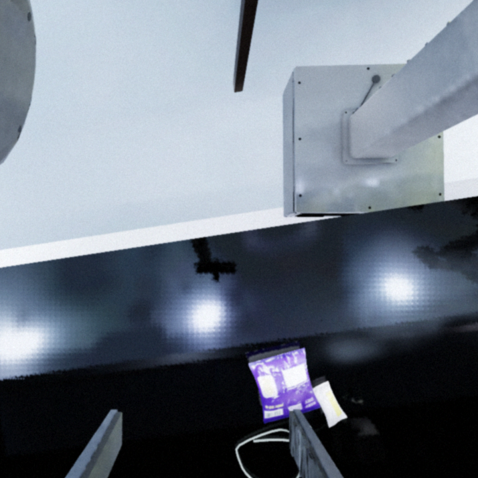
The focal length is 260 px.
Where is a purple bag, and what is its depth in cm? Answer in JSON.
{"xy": [274, 378], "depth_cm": 53.1}
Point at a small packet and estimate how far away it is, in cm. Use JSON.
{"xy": [323, 400], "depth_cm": 54.3}
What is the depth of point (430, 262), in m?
0.563
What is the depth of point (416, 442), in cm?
56.0
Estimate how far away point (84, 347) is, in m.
0.583
